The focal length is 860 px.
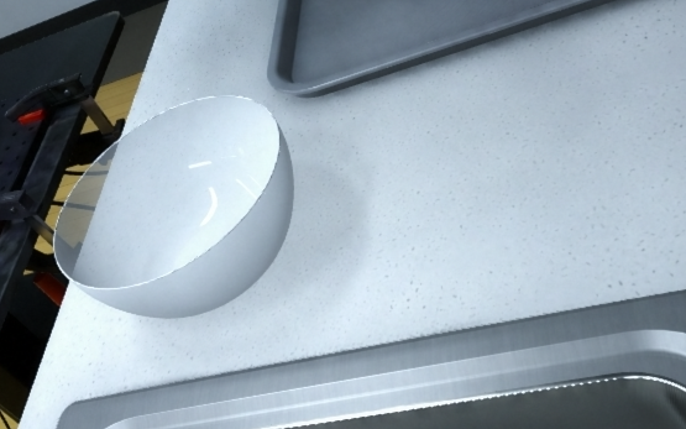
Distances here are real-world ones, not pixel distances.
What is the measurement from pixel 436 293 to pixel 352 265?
0.077m

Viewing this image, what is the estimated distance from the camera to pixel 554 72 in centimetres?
69.4

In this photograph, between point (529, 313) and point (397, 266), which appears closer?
point (529, 313)

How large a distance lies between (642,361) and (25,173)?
713mm

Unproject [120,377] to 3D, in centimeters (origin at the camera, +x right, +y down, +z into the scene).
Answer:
(-17.3, 12.7, 65.5)

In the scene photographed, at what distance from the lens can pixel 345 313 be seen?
1.997ft

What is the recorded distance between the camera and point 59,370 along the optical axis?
0.689 meters

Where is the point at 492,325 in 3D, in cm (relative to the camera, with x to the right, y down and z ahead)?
(9.4, 7.0, 55.0)

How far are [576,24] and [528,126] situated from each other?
119mm

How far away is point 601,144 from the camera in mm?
622

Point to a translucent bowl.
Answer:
[168,210]

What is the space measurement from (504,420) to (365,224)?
0.629 ft

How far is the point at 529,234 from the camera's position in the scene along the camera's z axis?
0.592m

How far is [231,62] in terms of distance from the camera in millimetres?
912

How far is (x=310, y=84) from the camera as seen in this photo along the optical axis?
786mm

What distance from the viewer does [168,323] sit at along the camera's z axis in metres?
0.675
